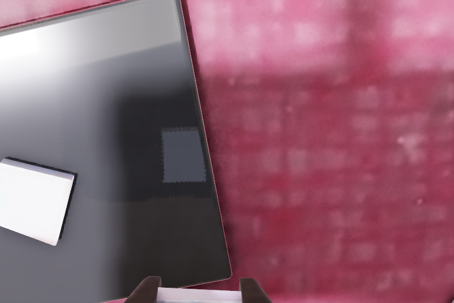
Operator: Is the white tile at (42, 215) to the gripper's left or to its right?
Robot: left
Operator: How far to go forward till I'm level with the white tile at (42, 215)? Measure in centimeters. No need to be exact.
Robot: 3
